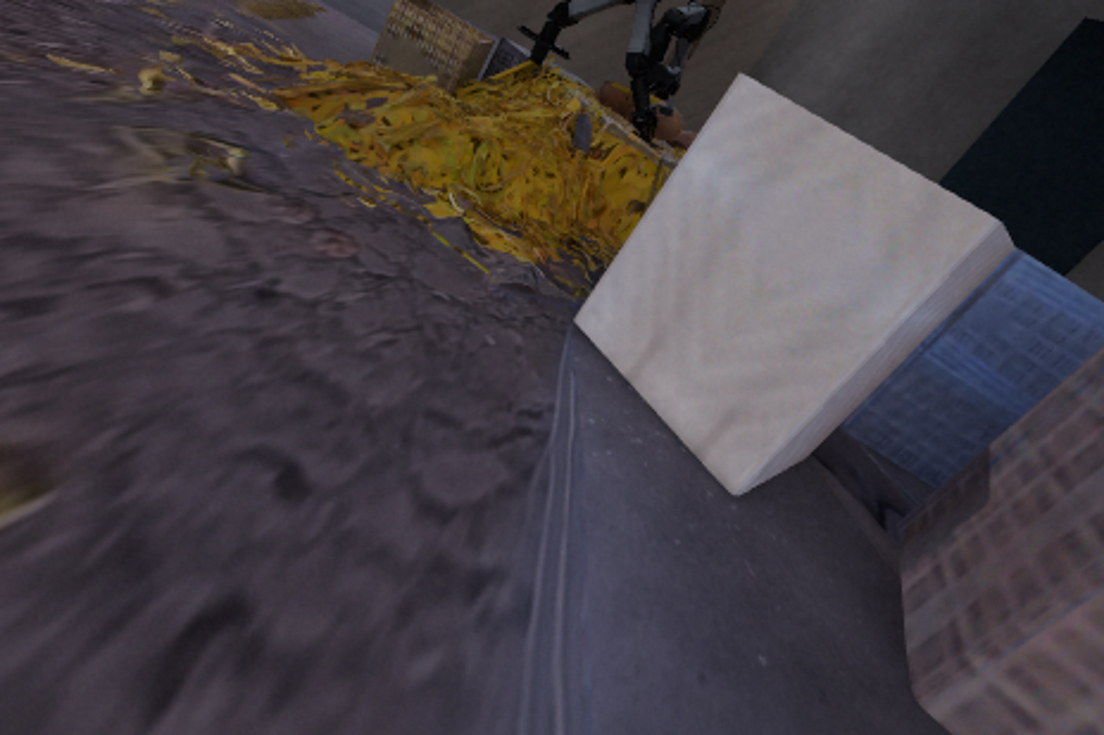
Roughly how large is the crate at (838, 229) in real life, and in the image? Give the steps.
Actual size ≈ 58.5 cm
Edges: (642, 396), (883, 154)
Apparent size = √((883 − 642)² + (396 − 154)²) = 342 px
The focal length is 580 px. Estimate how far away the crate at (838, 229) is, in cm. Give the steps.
Distance from the camera = focal length × actual size ÷ apparent size = 580 × 58.5 ÷ 342 = 99.2 cm
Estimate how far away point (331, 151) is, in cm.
138.0
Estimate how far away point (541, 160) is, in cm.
165.9
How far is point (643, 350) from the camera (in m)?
1.159
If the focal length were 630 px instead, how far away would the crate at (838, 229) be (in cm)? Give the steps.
Distance from the camera = focal length × actual size ÷ apparent size = 630 × 58.5 ÷ 342 = 107.8 cm
